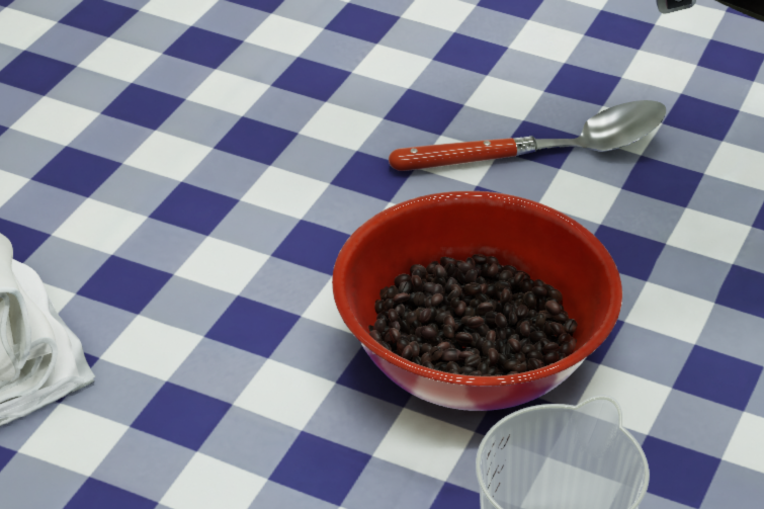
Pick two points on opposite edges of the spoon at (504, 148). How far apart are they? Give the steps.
Real span ≈ 18.7 cm
Endpoints: (397, 170), (664, 117)
Span in pixels = √((664 − 397)² + (170 − 117)²) = 272 px
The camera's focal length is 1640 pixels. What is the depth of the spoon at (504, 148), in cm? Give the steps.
Distance = focal length × real span ÷ span in pixels = 1640 × 18.7 ÷ 272 = 112.8 cm
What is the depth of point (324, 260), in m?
1.02
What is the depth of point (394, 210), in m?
0.97
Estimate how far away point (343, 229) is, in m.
1.04
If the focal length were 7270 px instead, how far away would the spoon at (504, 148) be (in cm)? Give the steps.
Distance = focal length × real span ÷ span in pixels = 7270 × 18.7 ÷ 272 = 499.8 cm
